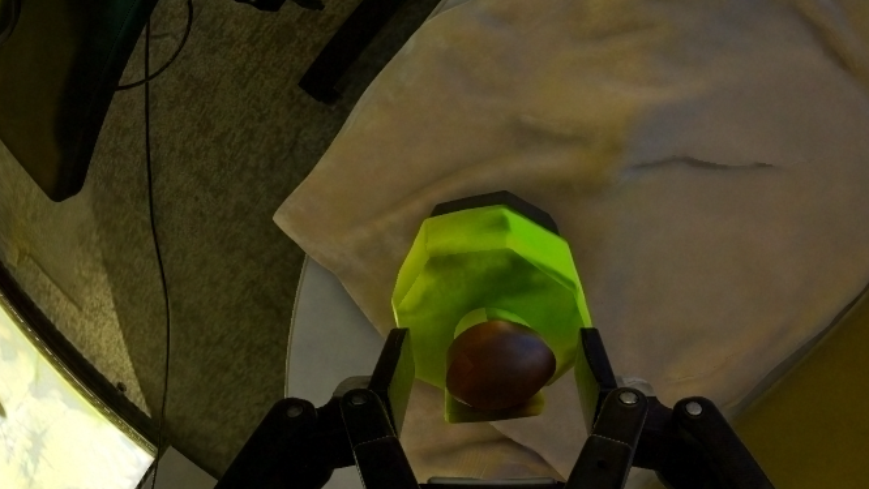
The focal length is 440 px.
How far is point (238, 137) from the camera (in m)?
0.860
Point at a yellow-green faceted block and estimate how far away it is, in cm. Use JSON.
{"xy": [497, 266], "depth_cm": 15.4}
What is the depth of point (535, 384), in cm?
15.3
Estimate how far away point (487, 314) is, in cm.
16.3
